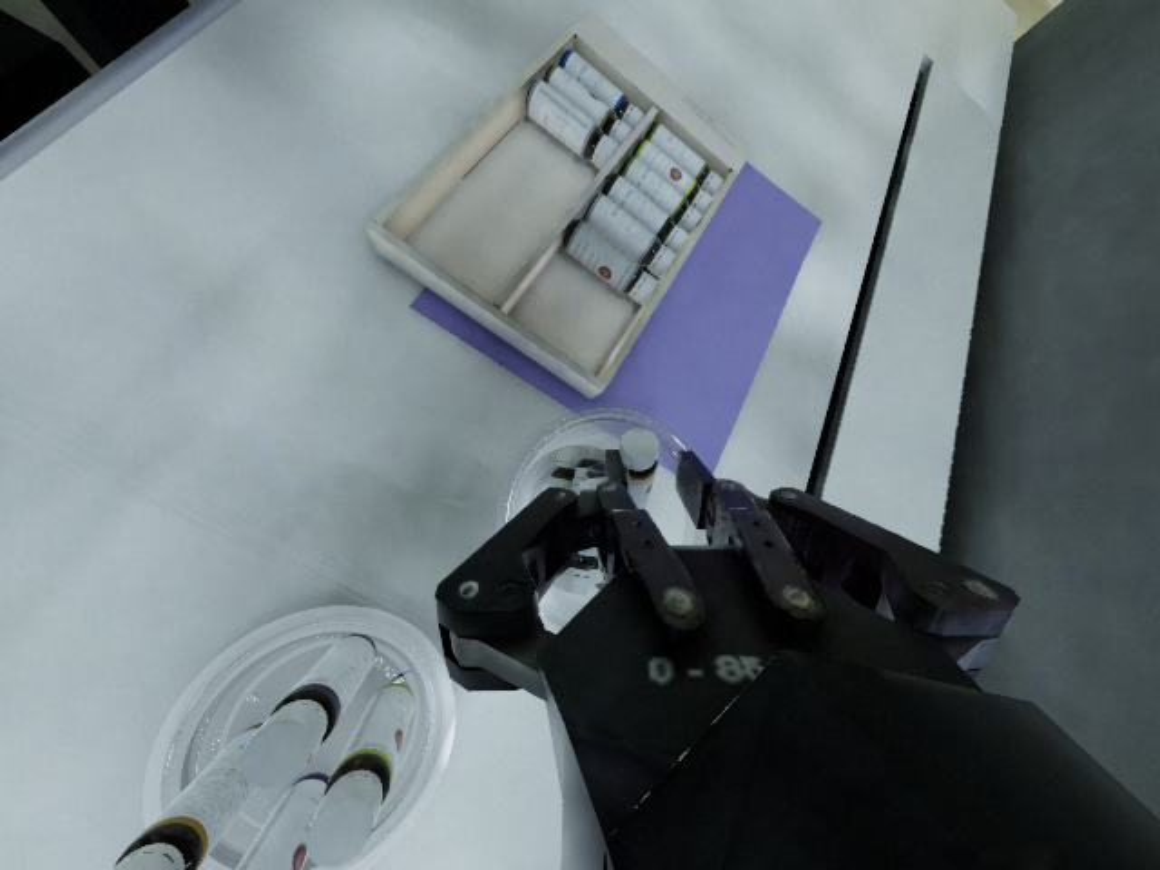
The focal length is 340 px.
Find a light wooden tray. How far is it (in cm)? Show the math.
Position in the image: (502, 202)
Opposite edges: (473, 120), (666, 291)
Size in pixels = √((666 - 473)² + (291 - 120)²) = 258 px
Real size ≈ 18.3 cm
Depth = focal length × real size / size in pixels = 340 × 18.3 / 258 = 24.1 cm
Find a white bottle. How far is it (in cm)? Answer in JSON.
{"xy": [606, 124], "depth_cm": 28.0}
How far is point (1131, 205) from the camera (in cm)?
36.6
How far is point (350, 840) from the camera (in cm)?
12.3
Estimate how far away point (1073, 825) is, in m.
0.029
